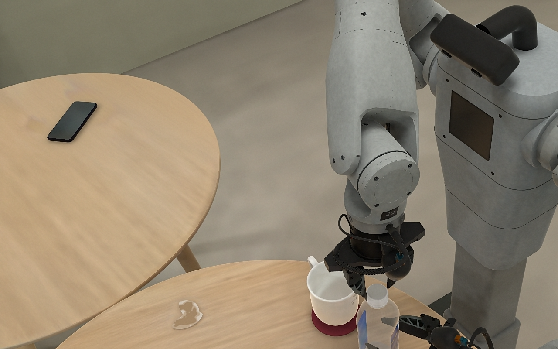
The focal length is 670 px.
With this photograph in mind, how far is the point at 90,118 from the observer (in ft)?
5.90

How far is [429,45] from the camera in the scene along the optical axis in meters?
1.07

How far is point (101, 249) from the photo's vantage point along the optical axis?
1.45 m

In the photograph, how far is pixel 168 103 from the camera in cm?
180.6

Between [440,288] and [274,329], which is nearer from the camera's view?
[274,329]

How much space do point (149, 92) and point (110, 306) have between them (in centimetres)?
71.6

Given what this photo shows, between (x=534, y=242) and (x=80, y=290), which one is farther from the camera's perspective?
(x=80, y=290)

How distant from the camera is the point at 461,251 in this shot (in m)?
1.26

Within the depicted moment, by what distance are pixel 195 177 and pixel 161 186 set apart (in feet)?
0.27

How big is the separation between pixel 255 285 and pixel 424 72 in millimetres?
537

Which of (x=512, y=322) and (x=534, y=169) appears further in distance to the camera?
(x=512, y=322)

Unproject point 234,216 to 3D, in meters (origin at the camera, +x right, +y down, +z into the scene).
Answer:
(-0.172, 0.160, 2.572)

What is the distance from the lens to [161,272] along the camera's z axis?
7.915 feet

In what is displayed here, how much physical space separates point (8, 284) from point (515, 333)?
106.9 centimetres

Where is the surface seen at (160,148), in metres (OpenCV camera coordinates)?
(-0.296, -0.064, 1.670)

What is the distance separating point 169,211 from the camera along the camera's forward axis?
1506 mm

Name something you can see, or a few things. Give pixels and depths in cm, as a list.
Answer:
- black phone (79,109): 182.0 cm
- brown sticker (193,314): 129.1 cm

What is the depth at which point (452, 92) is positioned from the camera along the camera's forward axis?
39.28 inches
